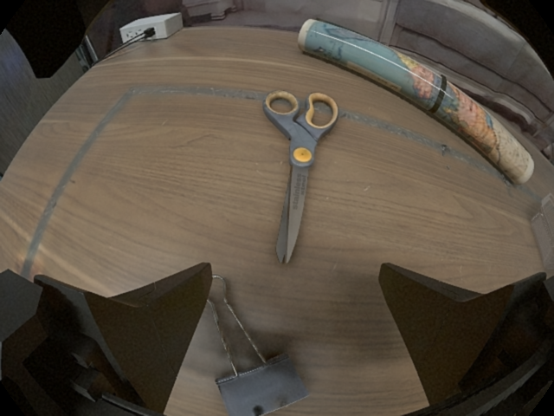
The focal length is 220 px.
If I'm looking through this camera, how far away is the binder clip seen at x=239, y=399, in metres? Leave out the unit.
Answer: 0.101
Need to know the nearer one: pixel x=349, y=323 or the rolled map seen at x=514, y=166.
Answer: pixel x=349, y=323
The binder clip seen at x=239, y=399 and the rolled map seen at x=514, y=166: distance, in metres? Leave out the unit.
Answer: 0.456
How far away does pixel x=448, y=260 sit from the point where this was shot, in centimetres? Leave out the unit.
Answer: 17.0
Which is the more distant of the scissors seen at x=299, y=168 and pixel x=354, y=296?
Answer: scissors seen at x=299, y=168
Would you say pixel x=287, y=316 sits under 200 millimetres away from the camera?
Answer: Yes
